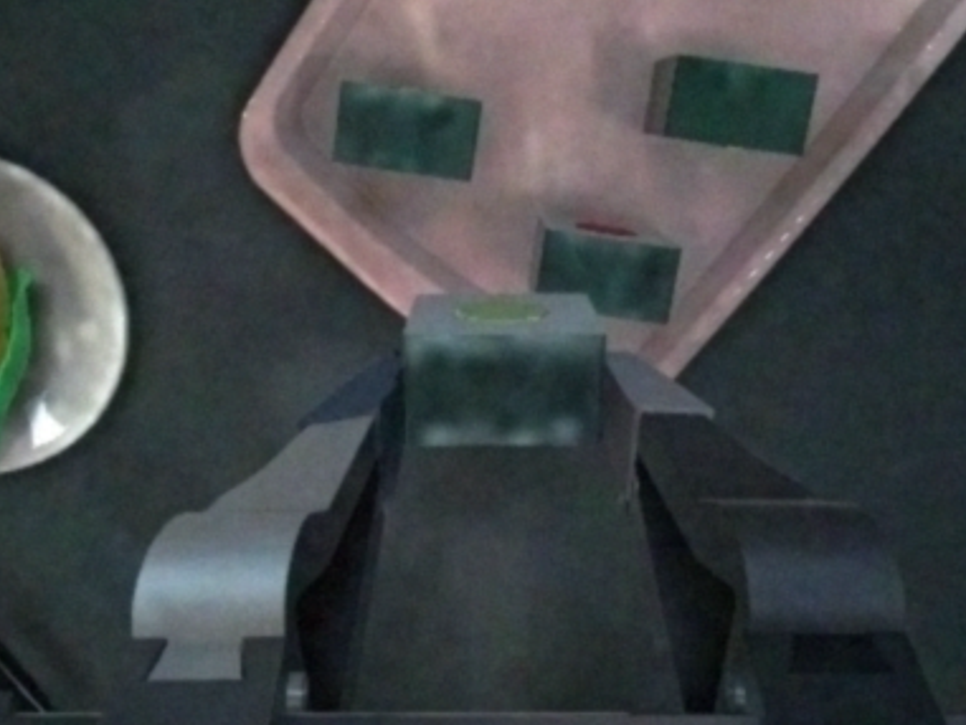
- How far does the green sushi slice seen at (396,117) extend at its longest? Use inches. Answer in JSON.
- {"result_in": 1.4}
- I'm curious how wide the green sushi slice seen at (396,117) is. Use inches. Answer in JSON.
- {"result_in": 0.8}
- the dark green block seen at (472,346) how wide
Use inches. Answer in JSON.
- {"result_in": 1.4}
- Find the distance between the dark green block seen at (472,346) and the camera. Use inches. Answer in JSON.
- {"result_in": 6.7}
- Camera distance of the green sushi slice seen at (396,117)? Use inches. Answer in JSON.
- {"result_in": 9.6}
